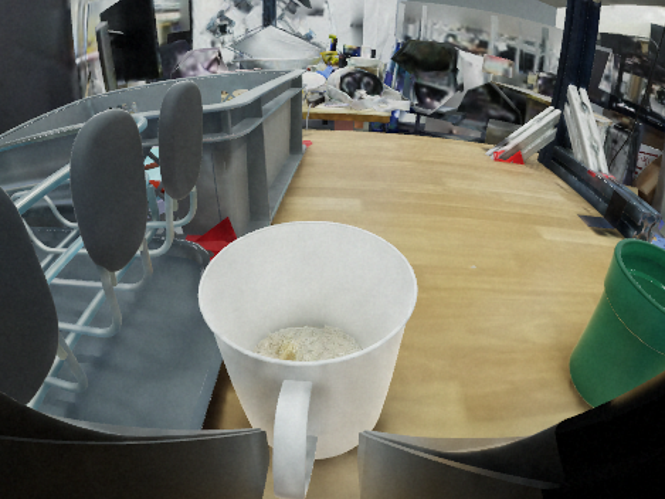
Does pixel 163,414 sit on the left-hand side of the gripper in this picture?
Yes
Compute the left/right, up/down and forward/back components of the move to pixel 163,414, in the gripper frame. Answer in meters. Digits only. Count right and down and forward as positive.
-0.07, 0.03, 0.04
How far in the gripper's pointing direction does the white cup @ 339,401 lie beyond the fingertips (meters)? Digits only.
0.02
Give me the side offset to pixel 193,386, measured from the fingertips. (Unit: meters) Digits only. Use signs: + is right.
-0.06
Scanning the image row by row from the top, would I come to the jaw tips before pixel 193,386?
No
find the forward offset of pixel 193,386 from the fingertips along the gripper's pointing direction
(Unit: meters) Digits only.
0.06
